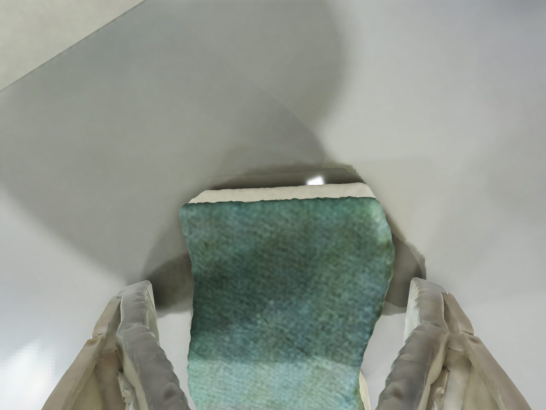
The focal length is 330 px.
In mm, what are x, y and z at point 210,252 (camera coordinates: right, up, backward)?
(-23, -17, -118)

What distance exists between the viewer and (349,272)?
11.8cm

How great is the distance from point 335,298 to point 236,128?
75 mm

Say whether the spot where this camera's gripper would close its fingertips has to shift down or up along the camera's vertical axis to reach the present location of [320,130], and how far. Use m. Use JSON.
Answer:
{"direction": "up", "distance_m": 0.069}

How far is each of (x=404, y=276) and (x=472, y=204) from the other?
4.2 cm

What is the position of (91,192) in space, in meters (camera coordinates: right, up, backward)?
(-0.076, 0.005, -0.137)

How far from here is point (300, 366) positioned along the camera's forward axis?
132 mm

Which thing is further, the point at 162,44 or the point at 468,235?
the point at 468,235

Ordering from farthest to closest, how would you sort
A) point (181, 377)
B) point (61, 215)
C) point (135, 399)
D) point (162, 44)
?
point (181, 377) → point (61, 215) → point (162, 44) → point (135, 399)

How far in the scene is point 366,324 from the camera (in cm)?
12.4

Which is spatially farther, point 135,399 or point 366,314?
point 366,314

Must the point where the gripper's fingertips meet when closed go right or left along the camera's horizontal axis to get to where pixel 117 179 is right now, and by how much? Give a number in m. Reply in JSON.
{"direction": "left", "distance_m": 0.068}

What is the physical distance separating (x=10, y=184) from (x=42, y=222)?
2.0cm

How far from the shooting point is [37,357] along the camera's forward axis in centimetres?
16.4

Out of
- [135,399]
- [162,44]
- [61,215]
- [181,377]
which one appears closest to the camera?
[135,399]

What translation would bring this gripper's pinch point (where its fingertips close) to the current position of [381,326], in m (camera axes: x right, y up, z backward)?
(0.049, -0.019, 0.000)

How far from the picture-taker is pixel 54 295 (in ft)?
0.500

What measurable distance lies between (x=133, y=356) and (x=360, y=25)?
0.129 metres

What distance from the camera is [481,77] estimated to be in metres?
0.123

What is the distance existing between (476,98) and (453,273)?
0.248ft

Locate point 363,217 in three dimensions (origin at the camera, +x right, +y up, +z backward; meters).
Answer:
(0.031, -0.004, -0.111)

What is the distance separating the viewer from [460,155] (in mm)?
132

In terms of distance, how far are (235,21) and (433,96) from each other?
0.079 m

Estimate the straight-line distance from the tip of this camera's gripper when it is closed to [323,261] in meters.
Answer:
0.047

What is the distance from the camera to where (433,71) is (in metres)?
0.122

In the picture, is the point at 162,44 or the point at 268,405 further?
the point at 268,405

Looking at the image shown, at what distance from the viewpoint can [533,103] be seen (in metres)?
0.126
